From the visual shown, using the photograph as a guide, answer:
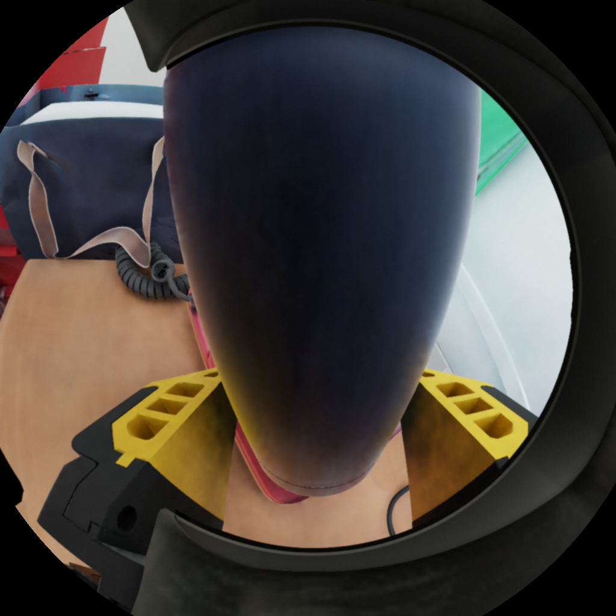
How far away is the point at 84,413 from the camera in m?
0.099

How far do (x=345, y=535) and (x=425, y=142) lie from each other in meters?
0.227

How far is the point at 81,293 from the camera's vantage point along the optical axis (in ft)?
0.440

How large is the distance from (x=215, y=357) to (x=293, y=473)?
0.052 meters

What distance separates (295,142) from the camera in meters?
0.020

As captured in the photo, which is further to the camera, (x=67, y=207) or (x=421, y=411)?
(x=67, y=207)

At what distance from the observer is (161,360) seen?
0.148 metres

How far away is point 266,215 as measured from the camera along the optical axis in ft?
0.082

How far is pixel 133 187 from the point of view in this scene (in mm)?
143

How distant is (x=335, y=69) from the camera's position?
1.5 centimetres

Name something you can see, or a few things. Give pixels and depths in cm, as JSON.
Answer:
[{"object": "coiled phone cord", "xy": [125, 271], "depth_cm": 15.0}]

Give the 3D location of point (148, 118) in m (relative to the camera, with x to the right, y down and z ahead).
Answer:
(-0.101, -0.120, 0.097)

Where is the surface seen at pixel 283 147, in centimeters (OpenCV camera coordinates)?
(-0.2, -1.6, 2.1)

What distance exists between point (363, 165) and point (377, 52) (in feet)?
0.044

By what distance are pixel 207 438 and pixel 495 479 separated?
2.99 inches

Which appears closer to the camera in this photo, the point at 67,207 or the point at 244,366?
the point at 244,366

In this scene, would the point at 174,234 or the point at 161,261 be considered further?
the point at 174,234

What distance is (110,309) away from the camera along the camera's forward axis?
0.144m
